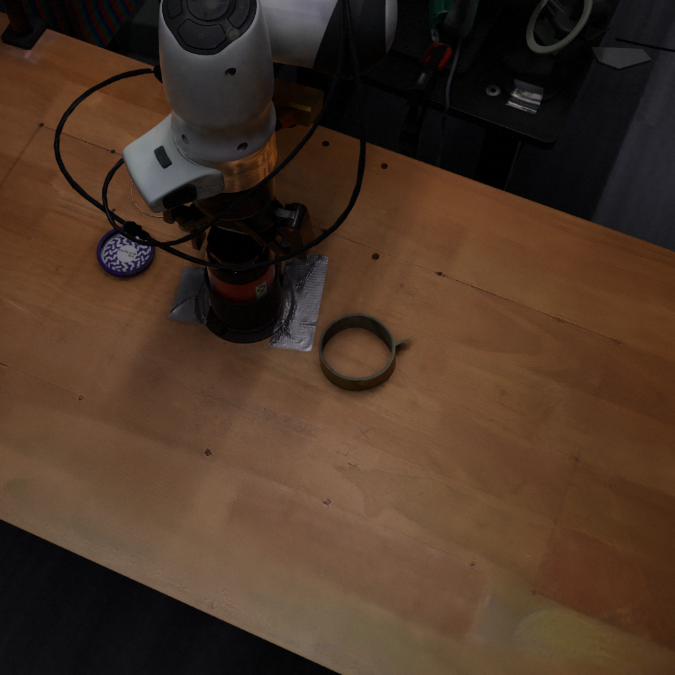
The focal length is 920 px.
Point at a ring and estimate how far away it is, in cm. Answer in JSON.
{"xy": [575, 20], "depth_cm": 113.7}
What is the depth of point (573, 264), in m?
1.086
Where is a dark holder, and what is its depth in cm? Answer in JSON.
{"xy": [230, 325], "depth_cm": 102.9}
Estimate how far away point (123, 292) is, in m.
1.058
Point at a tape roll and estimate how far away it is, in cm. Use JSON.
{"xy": [356, 321], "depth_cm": 103.1}
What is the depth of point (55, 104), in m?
1.174
